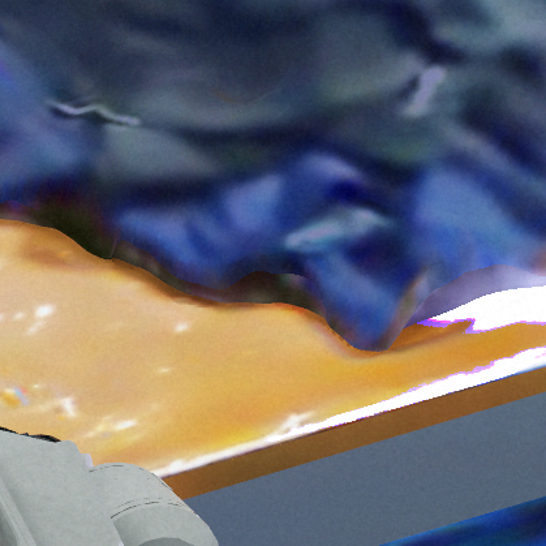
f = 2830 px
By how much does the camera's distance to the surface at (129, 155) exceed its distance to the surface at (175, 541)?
approximately 60 centimetres

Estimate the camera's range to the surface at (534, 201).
approximately 262 centimetres

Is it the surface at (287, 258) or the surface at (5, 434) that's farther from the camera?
the surface at (287, 258)

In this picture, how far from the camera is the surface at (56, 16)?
approximately 274 centimetres

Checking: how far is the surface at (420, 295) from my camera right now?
approximately 252 centimetres

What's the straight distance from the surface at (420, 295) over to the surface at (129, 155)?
approximately 31 centimetres

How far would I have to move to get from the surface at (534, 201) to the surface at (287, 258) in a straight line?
approximately 24 centimetres

